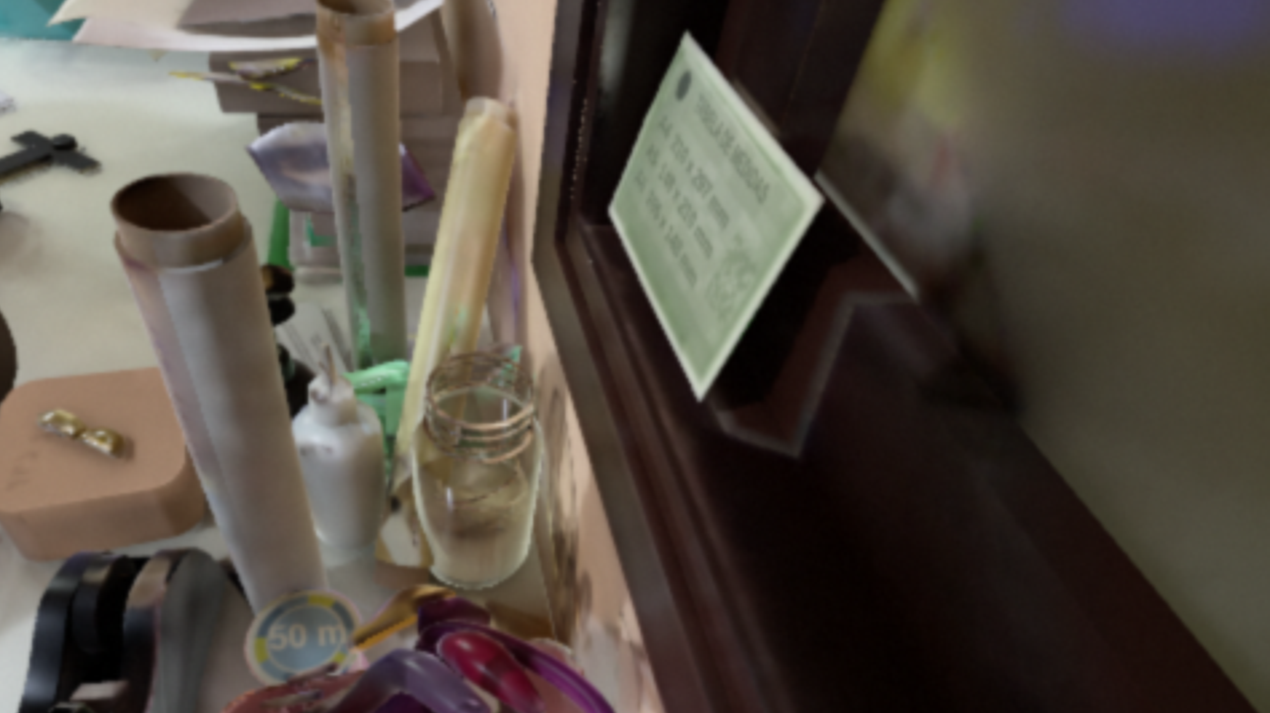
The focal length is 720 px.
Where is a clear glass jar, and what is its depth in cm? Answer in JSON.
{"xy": [480, 465], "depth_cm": 34.9}
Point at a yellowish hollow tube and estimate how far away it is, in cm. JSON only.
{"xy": [491, 148], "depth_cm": 40.3}
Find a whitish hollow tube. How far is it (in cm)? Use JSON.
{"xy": [218, 277], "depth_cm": 21.9}
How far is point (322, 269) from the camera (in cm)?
60.1
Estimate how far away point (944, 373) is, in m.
0.175
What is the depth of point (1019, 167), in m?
0.157
